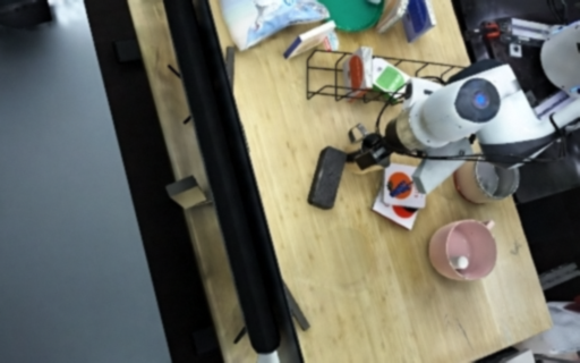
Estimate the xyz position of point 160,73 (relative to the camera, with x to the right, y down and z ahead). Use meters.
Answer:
(-0.256, -0.214, 1.130)

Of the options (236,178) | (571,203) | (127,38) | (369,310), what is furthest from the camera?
(571,203)

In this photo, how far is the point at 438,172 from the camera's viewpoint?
1.01m

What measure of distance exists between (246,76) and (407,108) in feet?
1.21

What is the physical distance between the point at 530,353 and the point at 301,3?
37.98 inches

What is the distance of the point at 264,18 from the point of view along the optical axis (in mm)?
1141

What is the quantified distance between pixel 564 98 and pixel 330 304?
31.69 inches

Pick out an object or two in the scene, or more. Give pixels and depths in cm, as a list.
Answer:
- white book (394, 213): 123.0 cm
- pink container (477, 244): 126.2 cm
- black block (324, 174): 117.5 cm

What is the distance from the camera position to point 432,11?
1249 millimetres

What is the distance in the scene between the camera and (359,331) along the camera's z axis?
117.3cm

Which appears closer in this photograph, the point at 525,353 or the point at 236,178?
the point at 236,178

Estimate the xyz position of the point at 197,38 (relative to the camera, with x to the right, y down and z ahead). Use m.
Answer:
(-0.121, -0.188, 0.749)

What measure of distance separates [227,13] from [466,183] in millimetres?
630

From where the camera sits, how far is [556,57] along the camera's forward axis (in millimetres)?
1345

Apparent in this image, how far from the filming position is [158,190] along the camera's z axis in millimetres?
1837

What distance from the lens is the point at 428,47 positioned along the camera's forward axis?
1.35m

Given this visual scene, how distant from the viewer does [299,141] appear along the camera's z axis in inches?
47.33

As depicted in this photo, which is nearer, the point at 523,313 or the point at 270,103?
the point at 270,103
